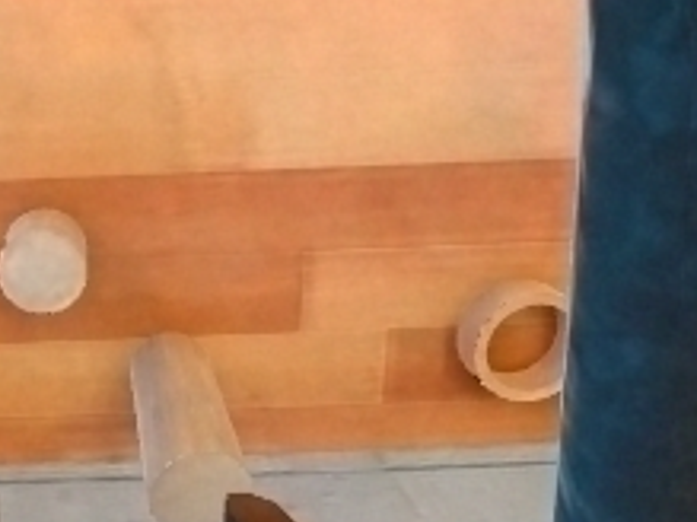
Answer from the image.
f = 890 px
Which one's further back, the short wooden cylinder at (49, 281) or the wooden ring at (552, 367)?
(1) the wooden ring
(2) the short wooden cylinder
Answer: (1) the wooden ring
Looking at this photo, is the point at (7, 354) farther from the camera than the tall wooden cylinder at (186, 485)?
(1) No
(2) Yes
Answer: (2) Yes
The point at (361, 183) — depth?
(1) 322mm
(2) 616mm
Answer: (1) 322mm
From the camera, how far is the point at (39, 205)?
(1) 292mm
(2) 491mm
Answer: (1) 292mm
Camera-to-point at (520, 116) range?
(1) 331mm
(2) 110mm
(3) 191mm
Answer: (1) 331mm
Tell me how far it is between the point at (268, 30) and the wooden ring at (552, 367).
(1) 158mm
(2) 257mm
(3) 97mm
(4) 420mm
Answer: (1) 158mm
